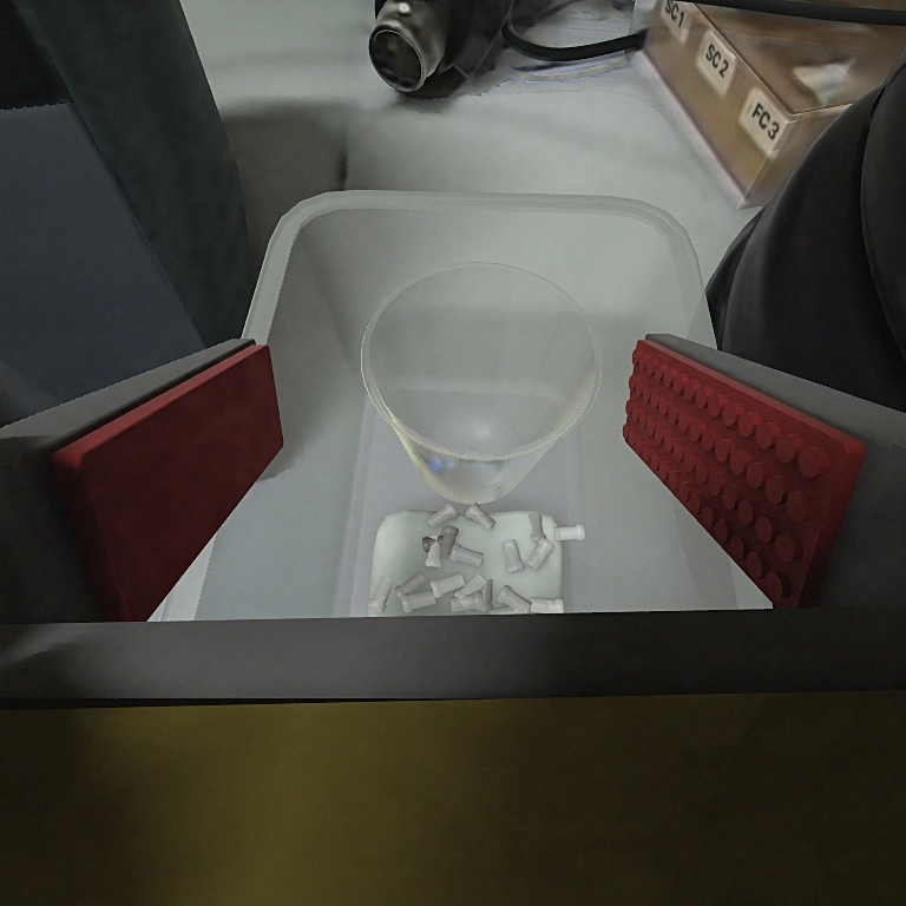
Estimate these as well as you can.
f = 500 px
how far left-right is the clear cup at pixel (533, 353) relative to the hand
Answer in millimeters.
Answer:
right by 28mm
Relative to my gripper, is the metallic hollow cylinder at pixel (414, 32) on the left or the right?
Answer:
left
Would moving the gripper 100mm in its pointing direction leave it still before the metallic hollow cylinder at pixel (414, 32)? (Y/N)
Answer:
Y
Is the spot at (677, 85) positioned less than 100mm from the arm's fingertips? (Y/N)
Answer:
N
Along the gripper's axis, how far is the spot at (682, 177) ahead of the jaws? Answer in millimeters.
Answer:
197mm
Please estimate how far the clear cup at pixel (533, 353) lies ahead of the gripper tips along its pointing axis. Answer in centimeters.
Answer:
6.1cm
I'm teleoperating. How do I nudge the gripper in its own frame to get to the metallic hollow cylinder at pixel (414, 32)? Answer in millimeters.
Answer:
left by 15mm, then up by 126mm, then forward by 209mm
